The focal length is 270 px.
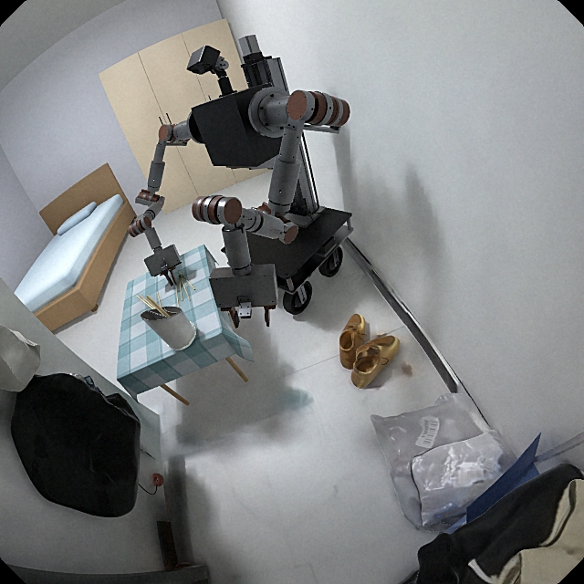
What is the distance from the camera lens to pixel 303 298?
4.453 ft

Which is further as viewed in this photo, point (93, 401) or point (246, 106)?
point (246, 106)

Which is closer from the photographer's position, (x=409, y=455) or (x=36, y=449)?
(x=36, y=449)

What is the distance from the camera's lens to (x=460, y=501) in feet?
1.70

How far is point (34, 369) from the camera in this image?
1.448 ft

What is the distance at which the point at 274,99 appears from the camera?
0.68 metres

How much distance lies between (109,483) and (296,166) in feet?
3.42

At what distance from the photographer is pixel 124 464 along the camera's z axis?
62.1 centimetres

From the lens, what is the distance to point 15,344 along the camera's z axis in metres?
0.38

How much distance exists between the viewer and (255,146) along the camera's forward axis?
33.03 inches

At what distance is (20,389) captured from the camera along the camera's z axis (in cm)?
39.8

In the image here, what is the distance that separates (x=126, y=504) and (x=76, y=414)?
1.087 feet

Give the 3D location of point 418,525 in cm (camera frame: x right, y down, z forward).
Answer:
(40.3, 74.3, 57.4)

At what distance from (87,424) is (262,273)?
667mm

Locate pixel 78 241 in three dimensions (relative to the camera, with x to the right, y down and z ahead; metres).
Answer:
(-2.133, -0.507, 2.109)

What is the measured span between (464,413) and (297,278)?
87.1 centimetres

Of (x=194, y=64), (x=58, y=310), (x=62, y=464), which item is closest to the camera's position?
(x=62, y=464)
